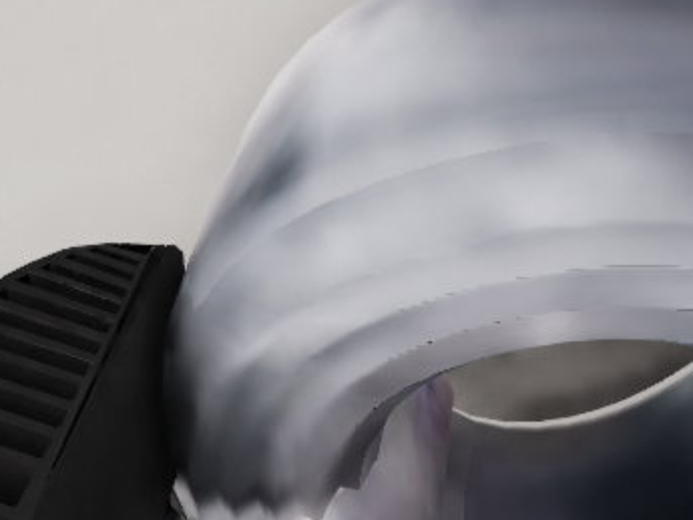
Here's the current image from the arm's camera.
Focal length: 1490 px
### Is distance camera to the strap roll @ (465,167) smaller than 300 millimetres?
Yes

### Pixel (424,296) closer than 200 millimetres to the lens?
Yes

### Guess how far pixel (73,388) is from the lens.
That's 135 millimetres.

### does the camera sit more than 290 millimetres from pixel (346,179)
No

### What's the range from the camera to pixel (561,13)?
Around 134 millimetres.

